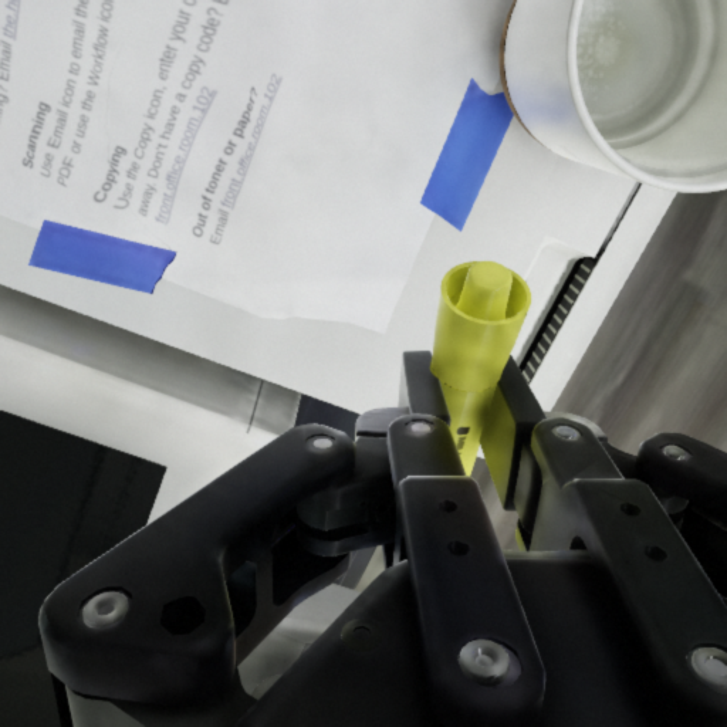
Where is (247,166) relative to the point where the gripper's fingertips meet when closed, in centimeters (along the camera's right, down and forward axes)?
(-7.6, -9.6, 13.7)

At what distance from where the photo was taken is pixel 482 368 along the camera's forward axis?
0.14 metres

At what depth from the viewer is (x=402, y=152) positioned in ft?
1.01

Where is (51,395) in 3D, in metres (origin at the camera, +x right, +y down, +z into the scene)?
(-0.153, 0.016, 0.332)

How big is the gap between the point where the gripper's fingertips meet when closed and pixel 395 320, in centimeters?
16.9

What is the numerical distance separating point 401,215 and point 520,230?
58 millimetres

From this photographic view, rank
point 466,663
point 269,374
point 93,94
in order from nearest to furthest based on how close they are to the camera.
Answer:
point 466,663, point 93,94, point 269,374

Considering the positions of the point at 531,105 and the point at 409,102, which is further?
the point at 409,102

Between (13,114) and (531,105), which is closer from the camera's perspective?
(531,105)

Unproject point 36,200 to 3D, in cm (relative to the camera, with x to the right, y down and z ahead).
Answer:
(-15.1, -7.5, 31.2)

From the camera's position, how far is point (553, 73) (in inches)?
8.10

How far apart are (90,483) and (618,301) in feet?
4.06

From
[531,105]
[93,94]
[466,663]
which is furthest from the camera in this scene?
[93,94]

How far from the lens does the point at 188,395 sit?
343 millimetres

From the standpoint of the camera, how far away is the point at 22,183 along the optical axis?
0.31 m

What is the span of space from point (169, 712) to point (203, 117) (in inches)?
10.68

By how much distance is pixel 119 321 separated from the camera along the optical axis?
0.34 m

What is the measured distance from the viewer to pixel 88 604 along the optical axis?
3.24 inches

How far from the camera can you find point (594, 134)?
198mm

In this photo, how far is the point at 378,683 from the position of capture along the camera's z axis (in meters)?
0.08

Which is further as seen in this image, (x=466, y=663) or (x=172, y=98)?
(x=172, y=98)

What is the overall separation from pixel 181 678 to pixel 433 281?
27.1cm

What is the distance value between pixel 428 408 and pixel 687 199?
1.35m

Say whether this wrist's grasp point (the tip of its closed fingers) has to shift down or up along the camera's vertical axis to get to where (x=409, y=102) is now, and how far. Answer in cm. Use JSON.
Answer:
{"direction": "up", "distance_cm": 12.1}

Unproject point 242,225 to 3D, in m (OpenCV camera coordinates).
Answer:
(-0.057, -0.065, 0.319)

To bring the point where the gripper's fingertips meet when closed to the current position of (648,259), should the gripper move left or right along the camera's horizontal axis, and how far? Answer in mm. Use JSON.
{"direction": "right", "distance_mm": 544}

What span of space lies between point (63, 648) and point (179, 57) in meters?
0.27
